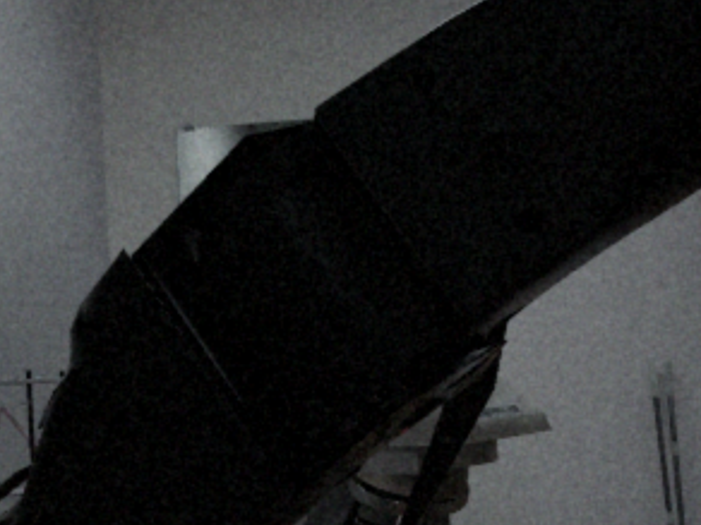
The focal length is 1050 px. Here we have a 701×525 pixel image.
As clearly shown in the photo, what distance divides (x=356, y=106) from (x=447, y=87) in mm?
22

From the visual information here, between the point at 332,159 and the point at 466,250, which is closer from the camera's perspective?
the point at 466,250

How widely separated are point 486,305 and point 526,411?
1.228 ft

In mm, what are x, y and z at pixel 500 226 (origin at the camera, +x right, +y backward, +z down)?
(35, -240, -8)

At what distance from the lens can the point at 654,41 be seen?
241 mm

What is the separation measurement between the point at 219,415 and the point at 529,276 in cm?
8.4

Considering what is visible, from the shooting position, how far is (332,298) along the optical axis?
0.249 metres

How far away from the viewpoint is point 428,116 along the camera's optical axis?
0.248 m

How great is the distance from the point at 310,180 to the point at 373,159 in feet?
0.063

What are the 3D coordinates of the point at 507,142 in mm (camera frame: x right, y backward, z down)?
(37, -242, -28)

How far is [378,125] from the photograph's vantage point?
0.818ft

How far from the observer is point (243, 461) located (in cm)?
25.8

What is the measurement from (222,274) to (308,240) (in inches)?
0.99

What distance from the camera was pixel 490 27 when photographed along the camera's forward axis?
0.826 feet

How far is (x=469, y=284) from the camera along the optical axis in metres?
0.238

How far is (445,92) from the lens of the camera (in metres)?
0.249

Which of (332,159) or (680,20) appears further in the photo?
(332,159)

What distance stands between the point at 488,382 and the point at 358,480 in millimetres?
325

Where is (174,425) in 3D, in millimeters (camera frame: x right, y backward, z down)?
(-45, -268, 42)

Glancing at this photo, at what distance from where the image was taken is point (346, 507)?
27.32 inches
